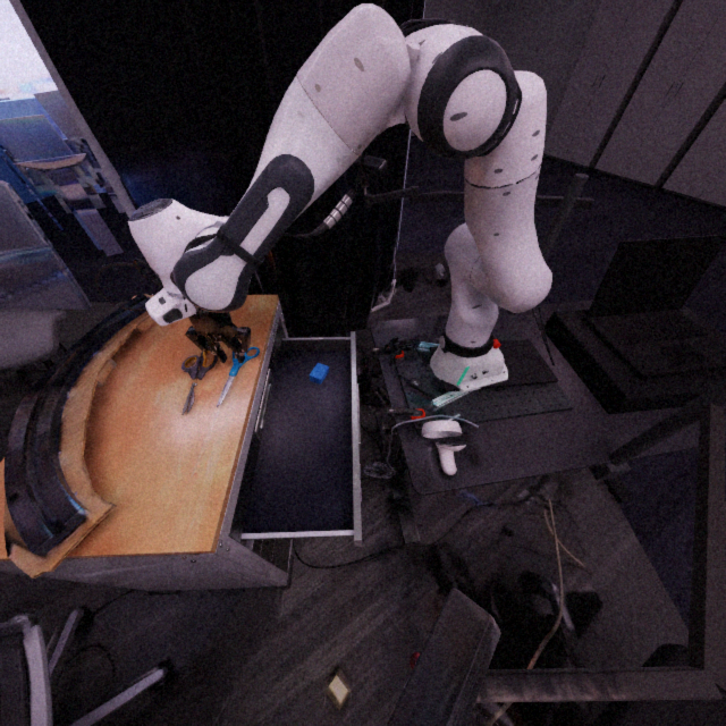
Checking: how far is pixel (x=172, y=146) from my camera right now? 96.0 cm.
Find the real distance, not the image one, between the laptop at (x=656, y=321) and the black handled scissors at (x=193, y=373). 137.2 cm.
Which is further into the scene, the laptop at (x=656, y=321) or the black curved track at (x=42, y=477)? The laptop.
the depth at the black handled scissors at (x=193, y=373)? 71.3 cm.
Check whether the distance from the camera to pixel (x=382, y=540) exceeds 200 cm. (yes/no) No.
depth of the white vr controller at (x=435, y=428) 68.2 cm.
